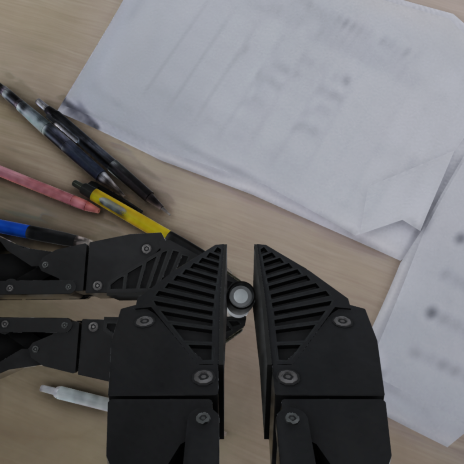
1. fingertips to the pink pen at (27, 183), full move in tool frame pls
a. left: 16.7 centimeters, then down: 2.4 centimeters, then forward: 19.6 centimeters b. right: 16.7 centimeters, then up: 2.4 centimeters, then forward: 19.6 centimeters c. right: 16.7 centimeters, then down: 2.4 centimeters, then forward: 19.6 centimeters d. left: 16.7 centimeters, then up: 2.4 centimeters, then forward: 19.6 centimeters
a. left: 16.7 centimeters, then down: 2.4 centimeters, then forward: 19.6 centimeters
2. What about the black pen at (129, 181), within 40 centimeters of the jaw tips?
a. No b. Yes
b. Yes
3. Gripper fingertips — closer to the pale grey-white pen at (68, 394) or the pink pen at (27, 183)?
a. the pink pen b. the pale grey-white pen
b. the pale grey-white pen
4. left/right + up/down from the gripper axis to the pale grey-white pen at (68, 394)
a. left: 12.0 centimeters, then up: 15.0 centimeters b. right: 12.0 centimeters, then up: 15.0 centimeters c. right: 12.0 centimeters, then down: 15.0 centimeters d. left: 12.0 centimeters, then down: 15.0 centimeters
d. left: 12.0 centimeters, then down: 15.0 centimeters
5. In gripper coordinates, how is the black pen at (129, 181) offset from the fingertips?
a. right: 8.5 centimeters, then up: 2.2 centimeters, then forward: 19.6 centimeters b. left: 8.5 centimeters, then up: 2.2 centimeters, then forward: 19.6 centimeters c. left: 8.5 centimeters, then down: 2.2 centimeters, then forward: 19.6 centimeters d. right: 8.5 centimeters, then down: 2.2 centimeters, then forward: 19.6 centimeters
c. left: 8.5 centimeters, then down: 2.2 centimeters, then forward: 19.6 centimeters
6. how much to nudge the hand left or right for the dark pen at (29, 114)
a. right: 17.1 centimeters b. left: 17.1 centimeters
b. left: 17.1 centimeters
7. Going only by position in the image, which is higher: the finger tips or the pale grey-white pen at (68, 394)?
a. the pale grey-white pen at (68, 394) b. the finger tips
b. the finger tips
